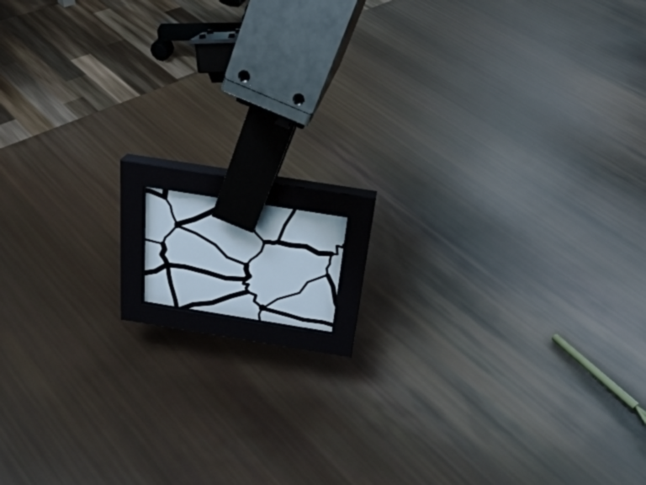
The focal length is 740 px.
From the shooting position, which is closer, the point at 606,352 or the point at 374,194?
the point at 374,194

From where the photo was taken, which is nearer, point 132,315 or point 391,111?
point 132,315

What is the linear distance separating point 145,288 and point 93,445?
0.327 ft

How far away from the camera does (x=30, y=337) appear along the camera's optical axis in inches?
19.56

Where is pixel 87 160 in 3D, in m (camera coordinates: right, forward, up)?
(-0.201, 0.633, 0.070)

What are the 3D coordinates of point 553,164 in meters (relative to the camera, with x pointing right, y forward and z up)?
(0.212, 0.682, 0.072)

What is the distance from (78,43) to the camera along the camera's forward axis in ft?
7.080

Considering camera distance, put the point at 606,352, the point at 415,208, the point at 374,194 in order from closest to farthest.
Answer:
the point at 374,194, the point at 606,352, the point at 415,208

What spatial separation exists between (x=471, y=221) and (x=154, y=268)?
278mm

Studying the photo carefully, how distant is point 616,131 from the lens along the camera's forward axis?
0.729 metres

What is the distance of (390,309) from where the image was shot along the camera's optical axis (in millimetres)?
540

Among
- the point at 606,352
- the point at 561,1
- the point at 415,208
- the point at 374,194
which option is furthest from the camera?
the point at 561,1

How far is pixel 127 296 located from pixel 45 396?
0.080m

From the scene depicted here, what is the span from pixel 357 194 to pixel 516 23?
1.792 feet

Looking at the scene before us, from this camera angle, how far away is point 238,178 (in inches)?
16.48

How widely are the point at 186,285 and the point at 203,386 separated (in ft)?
0.226

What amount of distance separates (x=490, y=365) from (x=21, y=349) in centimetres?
31.7

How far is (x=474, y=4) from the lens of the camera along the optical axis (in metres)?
0.901

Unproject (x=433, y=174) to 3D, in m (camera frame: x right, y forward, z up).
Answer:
(0.098, 0.657, 0.060)

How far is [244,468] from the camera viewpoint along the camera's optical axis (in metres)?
0.441

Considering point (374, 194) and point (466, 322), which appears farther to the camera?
point (466, 322)

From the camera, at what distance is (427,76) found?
77.4 cm

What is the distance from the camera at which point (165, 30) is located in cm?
205.2
